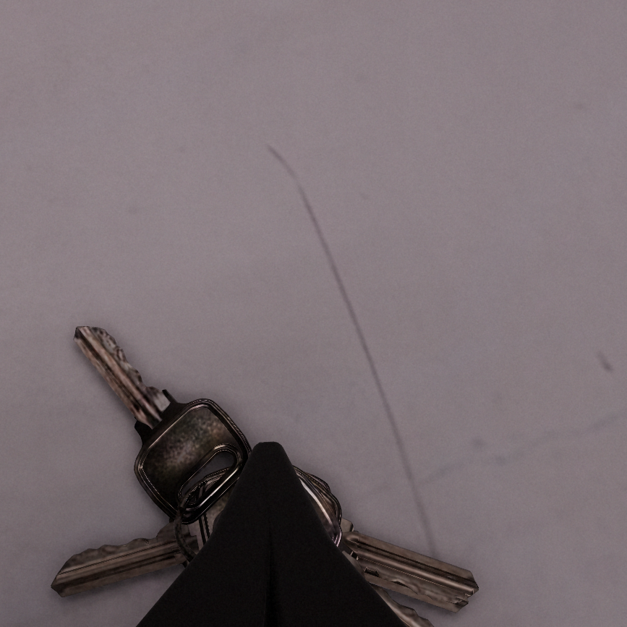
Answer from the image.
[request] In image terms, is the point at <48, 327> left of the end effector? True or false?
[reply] true
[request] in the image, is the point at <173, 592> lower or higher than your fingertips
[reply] lower
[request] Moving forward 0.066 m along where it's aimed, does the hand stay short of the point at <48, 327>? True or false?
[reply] false
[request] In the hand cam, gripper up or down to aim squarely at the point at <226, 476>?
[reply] down
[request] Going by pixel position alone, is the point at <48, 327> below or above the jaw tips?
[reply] above
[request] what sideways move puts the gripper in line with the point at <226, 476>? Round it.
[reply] 0.01 m to the left
